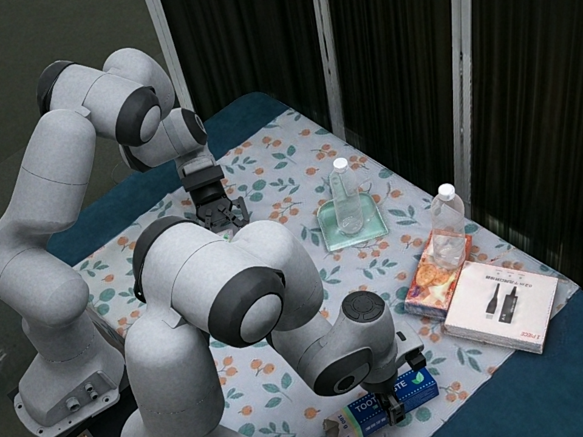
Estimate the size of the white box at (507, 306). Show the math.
True span ≈ 19.9 cm
Endpoints: (453, 295), (550, 316)
Span in the image = √((550 − 453)² + (316 − 295)²) = 99 px
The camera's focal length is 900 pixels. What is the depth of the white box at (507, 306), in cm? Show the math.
Depth = focal length × true span ÷ span in the image = 900 × 19.9 ÷ 99 = 180.9 cm
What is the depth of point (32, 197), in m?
1.472
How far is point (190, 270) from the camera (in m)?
1.081
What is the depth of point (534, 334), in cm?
175.6
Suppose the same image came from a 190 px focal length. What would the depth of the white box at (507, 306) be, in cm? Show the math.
Depth = focal length × true span ÷ span in the image = 190 × 19.9 ÷ 99 = 38.2 cm
